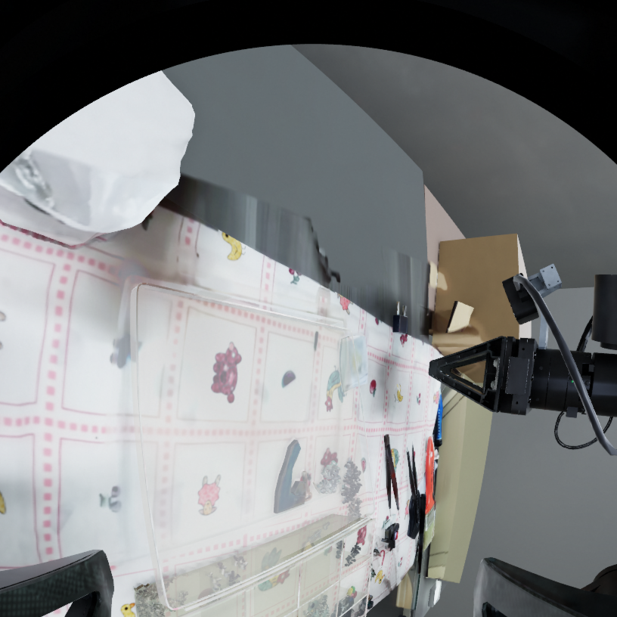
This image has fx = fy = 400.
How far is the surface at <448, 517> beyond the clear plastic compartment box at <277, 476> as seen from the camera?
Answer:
Around 0.390 metres
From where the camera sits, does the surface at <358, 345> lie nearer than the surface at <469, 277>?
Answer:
Yep
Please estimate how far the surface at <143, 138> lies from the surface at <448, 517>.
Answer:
Around 0.750 metres
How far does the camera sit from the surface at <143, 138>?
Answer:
Around 0.167 metres
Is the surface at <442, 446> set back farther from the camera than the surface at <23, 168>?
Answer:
Yep
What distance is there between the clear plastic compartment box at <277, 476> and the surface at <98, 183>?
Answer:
Around 0.210 metres
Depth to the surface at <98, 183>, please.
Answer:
Around 0.152 metres
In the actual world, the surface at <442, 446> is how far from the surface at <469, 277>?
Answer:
Around 0.284 metres
